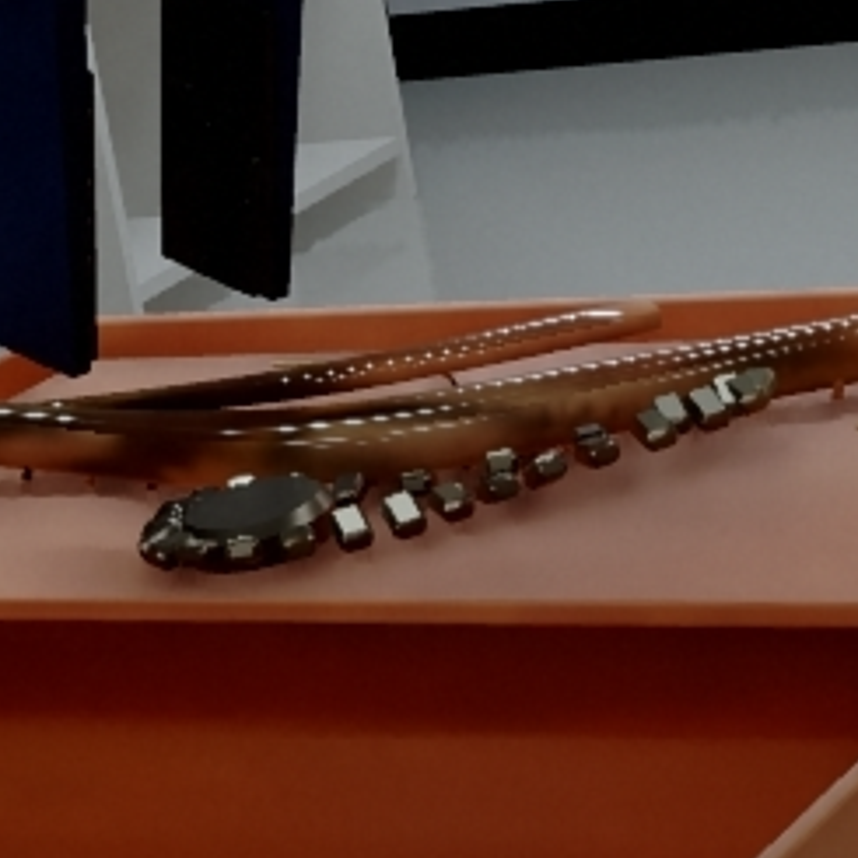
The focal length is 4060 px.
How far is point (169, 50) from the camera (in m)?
0.683
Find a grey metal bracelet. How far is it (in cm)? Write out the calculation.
Position in the image: (197, 527)
Endpoints: (140, 541), (360, 505)
Size in pixels = √((360 − 140)² + (541 − 505)²) = 223 px
Real size ≈ 3.7 cm
Depth = focal length × real size / size in pixels = 4060 × 3.7 / 223 = 67.4 cm
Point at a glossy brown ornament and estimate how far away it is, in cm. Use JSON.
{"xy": [229, 439], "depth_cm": 66.4}
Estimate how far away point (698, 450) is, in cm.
65.3
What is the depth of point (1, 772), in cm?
69.7
